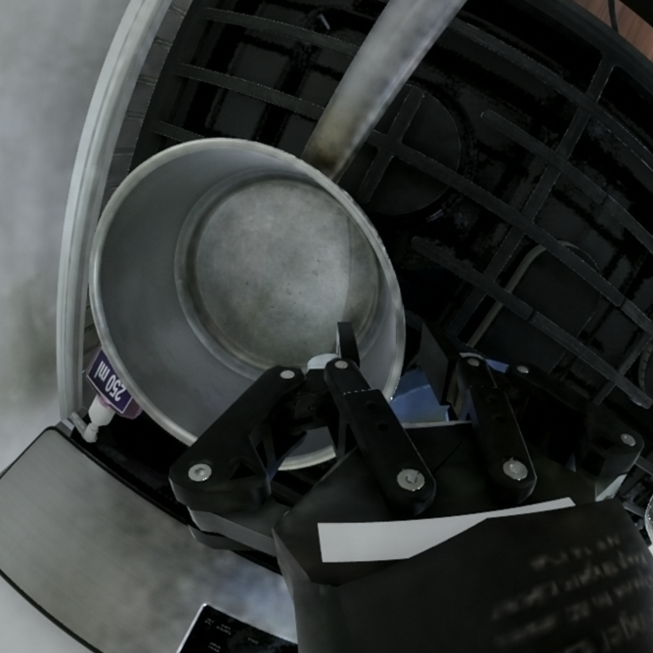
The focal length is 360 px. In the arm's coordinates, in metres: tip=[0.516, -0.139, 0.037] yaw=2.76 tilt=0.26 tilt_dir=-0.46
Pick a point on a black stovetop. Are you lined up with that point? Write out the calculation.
Black stovetop: at (604, 35)
Going straight down, the gripper lands at: (392, 309)
Gap right in the picture: about 0.142 m
Gap up in the picture: about 0.207 m
Picture right, in the arm's axes = (cos(yaw), sin(yaw)) = (cos(2.76), sin(2.76)) = (-0.928, 0.372)
Picture up, in the arm's axes = (-sin(yaw), cos(yaw)) = (-0.372, -0.928)
Move = gap right * picture right + gap up * picture up = 0.142 * (-0.928, 0.372) + 0.207 * (-0.372, -0.928) = (-0.209, -0.139) m
Goal = tip + move = (0.516, -0.139) + (-0.209, -0.139) = (0.307, -0.278) m
Distance to move = sqrt((-0.209)^2 + (-0.139)^2) = 0.251 m
Lined up (within 0.02 m)? 0.251 >= 0.02, so no
